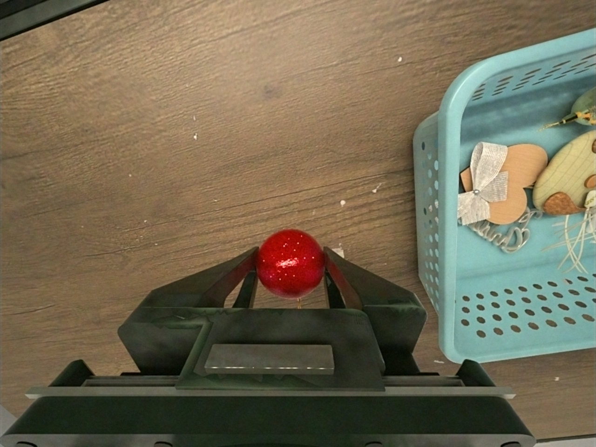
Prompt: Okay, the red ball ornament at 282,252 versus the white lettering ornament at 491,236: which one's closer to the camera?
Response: red ball ornament

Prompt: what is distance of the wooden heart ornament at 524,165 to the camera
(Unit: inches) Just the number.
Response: 7.4

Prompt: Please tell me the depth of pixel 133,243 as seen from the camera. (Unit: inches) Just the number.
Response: 9.2

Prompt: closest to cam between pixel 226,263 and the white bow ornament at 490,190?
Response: pixel 226,263

